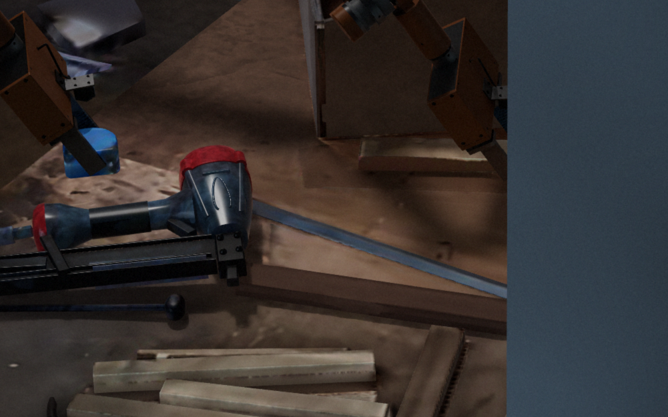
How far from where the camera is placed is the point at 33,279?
4.000 metres

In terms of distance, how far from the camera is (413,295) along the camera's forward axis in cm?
398.6

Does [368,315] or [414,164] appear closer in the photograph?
[368,315]

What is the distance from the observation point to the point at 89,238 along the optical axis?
4103mm

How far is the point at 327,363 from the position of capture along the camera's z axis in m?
3.855

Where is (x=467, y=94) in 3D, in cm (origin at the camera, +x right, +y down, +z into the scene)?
(16.9, -14.5, 413.4)

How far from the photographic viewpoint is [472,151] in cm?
417.1

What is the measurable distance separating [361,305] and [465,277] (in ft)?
0.493

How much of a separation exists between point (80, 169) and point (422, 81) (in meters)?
0.643

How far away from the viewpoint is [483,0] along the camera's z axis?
13.973 feet

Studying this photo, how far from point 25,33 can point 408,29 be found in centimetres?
56.0

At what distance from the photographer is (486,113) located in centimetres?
416.7

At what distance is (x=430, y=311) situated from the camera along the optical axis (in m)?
3.957

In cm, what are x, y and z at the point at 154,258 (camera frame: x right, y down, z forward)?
(-22.1, 6.2, 400.8)

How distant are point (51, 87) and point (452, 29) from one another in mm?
667
